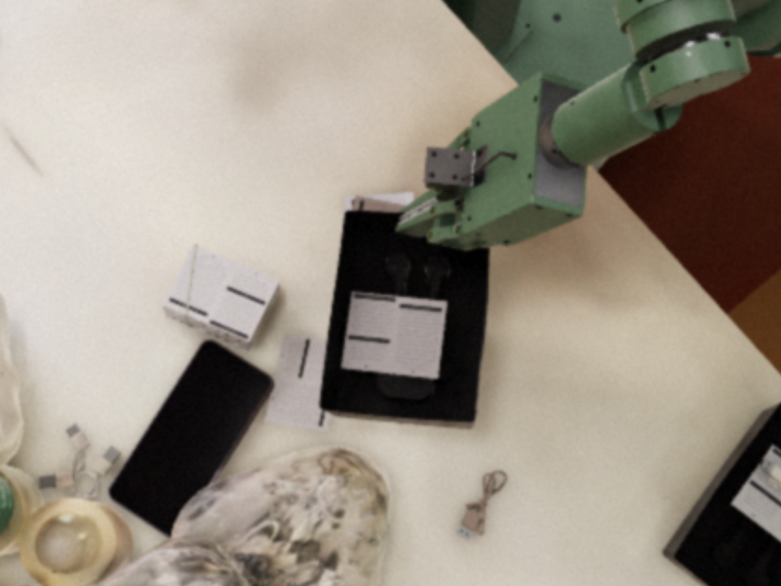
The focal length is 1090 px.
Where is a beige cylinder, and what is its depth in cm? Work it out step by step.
Pixel: (58, 553)
Edge pixels: (18, 544), (133, 544)
Size in pixels = 133 - 18 = 115 px
Physical size ≈ 9.8 cm
Distance = focal length · physical size / size in pixels = 1090 · 9.8 / 115 = 92.9 cm
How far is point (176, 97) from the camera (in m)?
1.077
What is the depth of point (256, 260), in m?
1.039
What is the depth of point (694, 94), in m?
0.607
